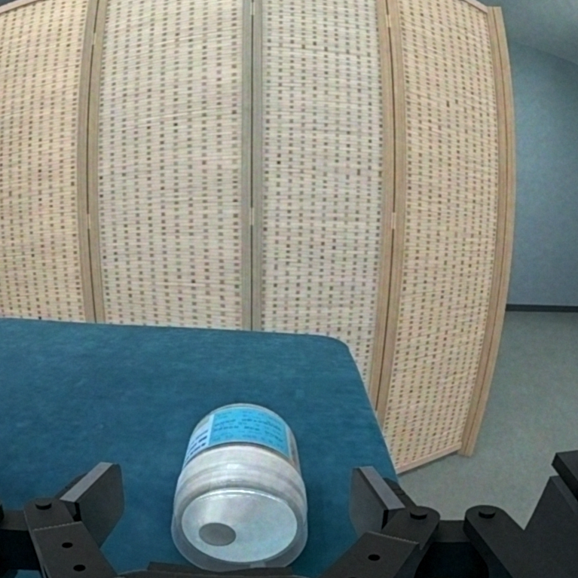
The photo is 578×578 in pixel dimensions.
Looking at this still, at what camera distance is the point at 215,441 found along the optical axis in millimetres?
187

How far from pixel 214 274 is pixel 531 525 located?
2.943 ft

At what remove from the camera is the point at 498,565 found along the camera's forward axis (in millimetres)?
58

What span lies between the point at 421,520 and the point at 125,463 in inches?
9.71

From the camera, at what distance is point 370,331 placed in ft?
3.502

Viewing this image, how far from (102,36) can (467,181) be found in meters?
1.205

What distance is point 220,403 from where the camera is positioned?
0.361m

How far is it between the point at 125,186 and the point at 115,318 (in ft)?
1.305

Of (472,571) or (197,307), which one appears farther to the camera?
(197,307)

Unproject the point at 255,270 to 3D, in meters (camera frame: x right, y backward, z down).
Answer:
(-0.085, -0.983, -0.049)

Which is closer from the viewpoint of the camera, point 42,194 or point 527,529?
point 527,529

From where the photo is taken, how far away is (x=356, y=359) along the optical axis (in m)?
1.079

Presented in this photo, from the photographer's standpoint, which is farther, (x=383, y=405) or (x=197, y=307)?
(x=383, y=405)

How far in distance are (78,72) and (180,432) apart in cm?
111.8

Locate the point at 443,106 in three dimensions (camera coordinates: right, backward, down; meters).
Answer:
(0.463, -0.988, -0.539)

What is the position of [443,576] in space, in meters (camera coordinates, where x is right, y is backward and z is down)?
(0.043, -0.075, 0.074)

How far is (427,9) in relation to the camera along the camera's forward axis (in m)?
0.910

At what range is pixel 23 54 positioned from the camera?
864 mm

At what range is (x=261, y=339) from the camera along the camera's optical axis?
0.553 m

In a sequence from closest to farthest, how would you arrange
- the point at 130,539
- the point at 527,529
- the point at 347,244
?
the point at 130,539 → the point at 527,529 → the point at 347,244

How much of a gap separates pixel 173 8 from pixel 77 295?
0.907m

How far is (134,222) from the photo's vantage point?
1.006 meters

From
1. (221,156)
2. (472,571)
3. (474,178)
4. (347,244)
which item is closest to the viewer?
(472,571)
